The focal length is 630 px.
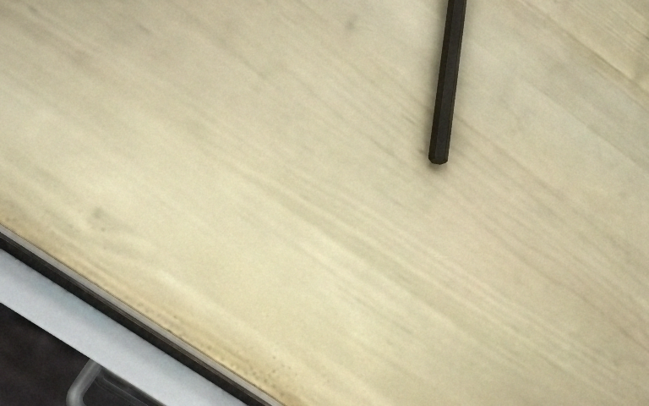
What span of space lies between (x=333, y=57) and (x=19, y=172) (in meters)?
0.138

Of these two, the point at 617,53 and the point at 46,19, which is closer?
the point at 46,19

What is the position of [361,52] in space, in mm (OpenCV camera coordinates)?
(17, -69, 289)

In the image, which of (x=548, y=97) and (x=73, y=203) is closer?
(x=73, y=203)

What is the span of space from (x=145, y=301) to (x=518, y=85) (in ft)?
0.669

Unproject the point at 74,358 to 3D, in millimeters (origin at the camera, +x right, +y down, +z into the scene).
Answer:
(-396, 246, 998)

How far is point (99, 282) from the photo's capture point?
0.757 ft

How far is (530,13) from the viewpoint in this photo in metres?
0.326

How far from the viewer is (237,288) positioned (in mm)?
246

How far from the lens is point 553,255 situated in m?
0.294

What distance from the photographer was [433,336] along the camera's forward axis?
0.266 meters

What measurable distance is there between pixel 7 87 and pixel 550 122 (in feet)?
0.800

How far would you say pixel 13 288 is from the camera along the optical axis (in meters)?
0.269

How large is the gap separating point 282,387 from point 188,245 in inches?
2.58

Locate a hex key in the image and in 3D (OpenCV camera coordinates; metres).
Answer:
(437, 154), at (0.050, -0.022, 0.279)

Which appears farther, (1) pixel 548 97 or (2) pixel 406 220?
(1) pixel 548 97

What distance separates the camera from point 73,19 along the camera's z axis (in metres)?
0.251

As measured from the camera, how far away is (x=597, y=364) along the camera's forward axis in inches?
11.31
